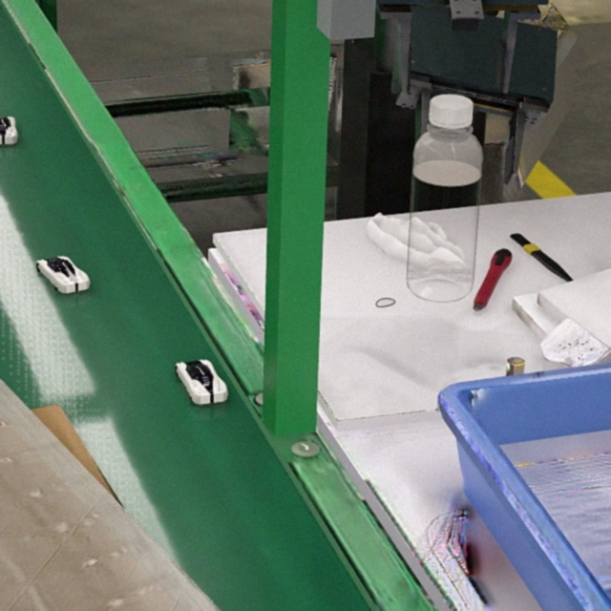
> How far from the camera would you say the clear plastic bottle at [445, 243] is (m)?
around 1.86 m
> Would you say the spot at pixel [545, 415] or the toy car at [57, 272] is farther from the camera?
the toy car at [57, 272]
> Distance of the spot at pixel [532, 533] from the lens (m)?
around 1.42 m
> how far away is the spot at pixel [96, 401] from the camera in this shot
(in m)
around 1.77 m
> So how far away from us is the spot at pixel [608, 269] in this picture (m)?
around 1.90 m
